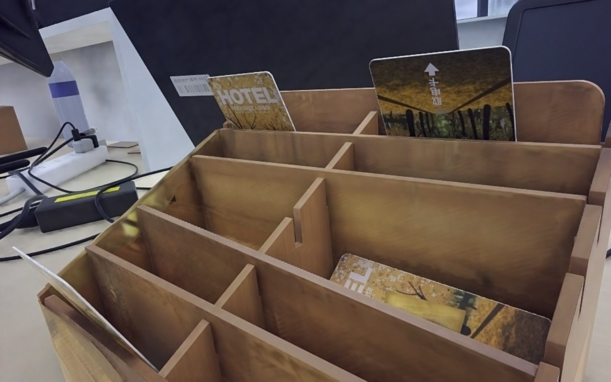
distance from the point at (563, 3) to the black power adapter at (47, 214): 51.8 inches
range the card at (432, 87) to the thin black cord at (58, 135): 30.7 inches
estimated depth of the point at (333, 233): 7.4 inches
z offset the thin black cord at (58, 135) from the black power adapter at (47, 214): 11.8 inches
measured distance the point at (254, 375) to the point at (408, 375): 2.0 inches
